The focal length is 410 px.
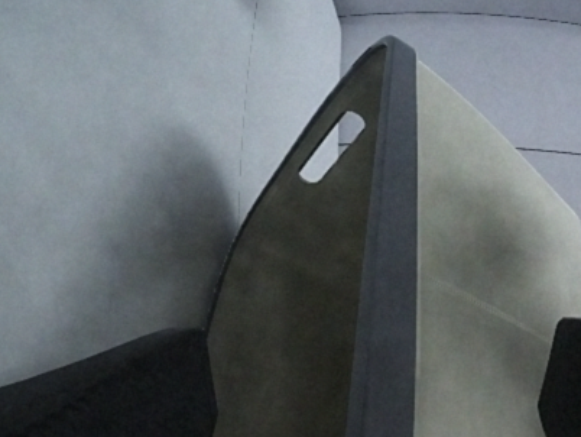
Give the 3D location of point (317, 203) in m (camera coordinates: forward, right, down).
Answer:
(0.366, 0.024, -0.014)

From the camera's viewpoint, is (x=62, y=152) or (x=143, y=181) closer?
(x=62, y=152)

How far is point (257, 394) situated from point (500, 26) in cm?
111.4

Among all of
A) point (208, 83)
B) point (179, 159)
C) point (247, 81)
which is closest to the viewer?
point (179, 159)

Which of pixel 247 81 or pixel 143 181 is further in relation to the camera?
pixel 247 81

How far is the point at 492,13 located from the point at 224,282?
1.065 m

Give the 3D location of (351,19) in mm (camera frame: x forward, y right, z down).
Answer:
(1068, 152, -577)

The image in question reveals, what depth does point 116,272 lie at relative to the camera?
0.232 metres

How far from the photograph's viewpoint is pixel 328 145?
89.9 cm

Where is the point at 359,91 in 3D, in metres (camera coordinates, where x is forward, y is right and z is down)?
(0.272, 0.045, -0.089)

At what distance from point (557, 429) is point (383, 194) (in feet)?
0.279

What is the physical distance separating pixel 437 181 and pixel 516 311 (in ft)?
0.199

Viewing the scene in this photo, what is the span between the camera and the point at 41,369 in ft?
0.542

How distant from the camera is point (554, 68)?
2.925ft

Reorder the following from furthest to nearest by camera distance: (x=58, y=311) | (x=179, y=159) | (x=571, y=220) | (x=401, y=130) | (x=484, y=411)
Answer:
(x=179, y=159) → (x=571, y=220) → (x=58, y=311) → (x=401, y=130) → (x=484, y=411)

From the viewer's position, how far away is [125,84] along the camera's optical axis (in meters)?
0.239

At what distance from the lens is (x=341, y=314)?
389mm

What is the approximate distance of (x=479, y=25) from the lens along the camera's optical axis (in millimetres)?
964

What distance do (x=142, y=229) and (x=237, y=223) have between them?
16.2 centimetres

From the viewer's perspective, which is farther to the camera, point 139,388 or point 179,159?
point 179,159

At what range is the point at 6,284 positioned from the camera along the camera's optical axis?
0.153 metres

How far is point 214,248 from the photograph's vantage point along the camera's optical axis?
365 millimetres

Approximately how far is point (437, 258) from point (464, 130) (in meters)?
0.095
